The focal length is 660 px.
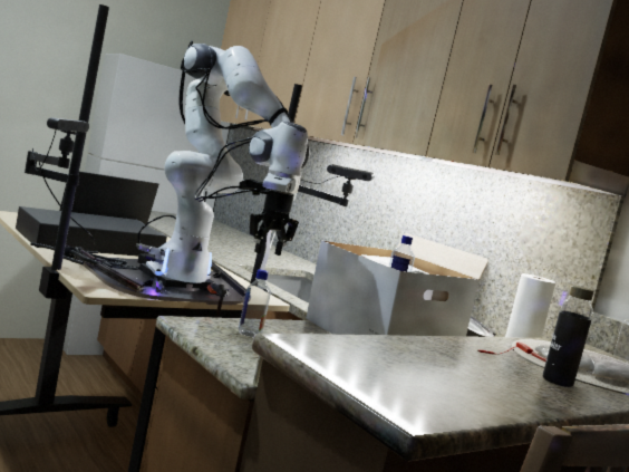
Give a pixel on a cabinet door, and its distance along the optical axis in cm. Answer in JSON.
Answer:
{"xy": [576, 19], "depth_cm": 189.2}

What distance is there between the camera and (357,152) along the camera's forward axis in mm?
3111

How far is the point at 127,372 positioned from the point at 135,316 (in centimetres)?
174.4

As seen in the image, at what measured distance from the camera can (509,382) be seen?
4.770 feet

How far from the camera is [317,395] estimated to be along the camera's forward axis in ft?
3.979

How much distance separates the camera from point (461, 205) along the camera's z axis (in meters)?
2.566

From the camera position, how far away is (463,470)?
1716mm

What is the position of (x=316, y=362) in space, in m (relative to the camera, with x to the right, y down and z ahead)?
(0.003, 0.248, 1.296)

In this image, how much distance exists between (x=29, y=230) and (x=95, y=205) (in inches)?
13.60

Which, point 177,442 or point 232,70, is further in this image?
point 232,70

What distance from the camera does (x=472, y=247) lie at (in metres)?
2.500

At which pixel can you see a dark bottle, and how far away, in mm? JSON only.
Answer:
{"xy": [576, 316], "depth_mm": 1496}

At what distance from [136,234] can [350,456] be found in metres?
1.479

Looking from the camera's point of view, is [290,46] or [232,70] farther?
[290,46]

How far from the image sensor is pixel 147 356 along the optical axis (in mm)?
3282

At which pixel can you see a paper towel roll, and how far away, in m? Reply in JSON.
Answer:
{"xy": [521, 320], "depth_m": 2.097}

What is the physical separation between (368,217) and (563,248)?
1.002 m

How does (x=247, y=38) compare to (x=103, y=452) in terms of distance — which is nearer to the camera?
(x=103, y=452)

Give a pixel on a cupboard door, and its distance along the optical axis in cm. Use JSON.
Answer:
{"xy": [400, 113], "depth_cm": 244.0}

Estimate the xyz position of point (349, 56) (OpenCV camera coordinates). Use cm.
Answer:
(14.5, -74.1, 272.6)

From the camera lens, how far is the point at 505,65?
207.6 centimetres
